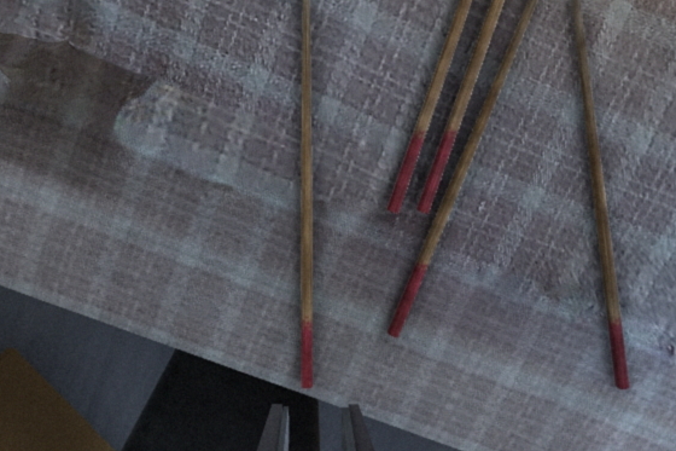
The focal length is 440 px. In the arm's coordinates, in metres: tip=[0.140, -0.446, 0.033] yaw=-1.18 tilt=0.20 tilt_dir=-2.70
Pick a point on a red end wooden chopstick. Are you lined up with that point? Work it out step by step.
Red end wooden chopstick: pixel (306, 165)
Going straight down, the gripper lands at: (313, 326)
Error right in the picture ≈ -0.003 m
Error up in the picture ≈ 0.094 m
Picture right, in the arm's axes = (cos(yaw), sin(yaw)) = (cos(-1.18), sin(-1.18)) = (0.381, -0.925)
Picture up, in the arm's axes = (-sin(yaw), cos(yaw)) = (0.925, 0.381)
Move = error right × picture right + error up × picture up = -0.003 × (0.381, -0.925) + 0.094 × (0.925, 0.381) = (0.086, 0.039) m
Target = tip + move = (0.140, -0.446) + (0.086, 0.039) = (0.226, -0.407) m
Distance to move = √(0.086² + 0.039²) = 0.094 m
Lined up (within 0.02 m)? 0.094 ≥ 0.02, so no
